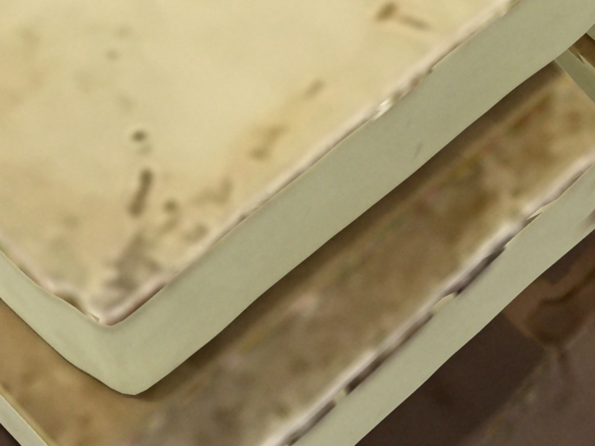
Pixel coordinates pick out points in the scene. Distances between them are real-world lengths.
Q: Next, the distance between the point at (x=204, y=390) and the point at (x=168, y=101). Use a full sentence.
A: distance from the point at (x=204, y=390) to the point at (x=168, y=101) is roughly 2.6 inches
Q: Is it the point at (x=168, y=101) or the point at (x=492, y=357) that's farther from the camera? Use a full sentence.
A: Comparing how far the point at (x=168, y=101) and the point at (x=492, y=357) are from the camera, the farther is the point at (x=492, y=357).
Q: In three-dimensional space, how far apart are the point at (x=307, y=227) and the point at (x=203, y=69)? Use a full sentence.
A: Measured point to point, the point at (x=307, y=227) and the point at (x=203, y=69) are 1.6 inches apart.
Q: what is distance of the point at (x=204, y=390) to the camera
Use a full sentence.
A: Relative to the camera, the point at (x=204, y=390) sits at a depth of 19.3 inches.
